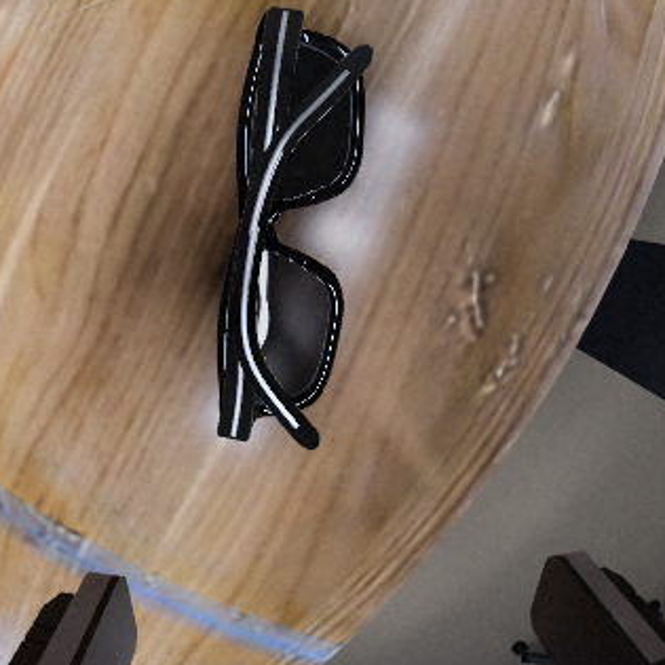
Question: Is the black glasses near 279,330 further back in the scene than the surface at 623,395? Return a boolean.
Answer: false

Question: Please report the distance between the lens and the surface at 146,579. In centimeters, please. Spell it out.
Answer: twenty-one centimetres

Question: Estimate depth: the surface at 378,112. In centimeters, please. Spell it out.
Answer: sixteen centimetres

